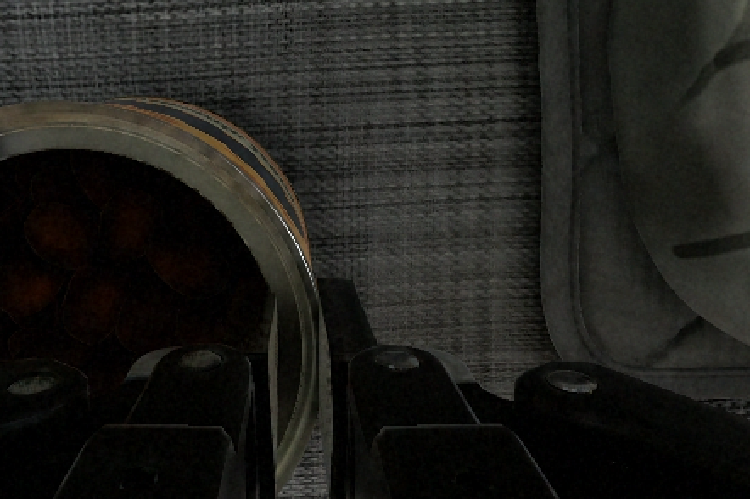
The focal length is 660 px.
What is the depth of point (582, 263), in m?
0.177
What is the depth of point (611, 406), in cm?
6.7
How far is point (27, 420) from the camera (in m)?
0.067
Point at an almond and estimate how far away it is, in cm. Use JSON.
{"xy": [123, 211], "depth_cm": 13.2}
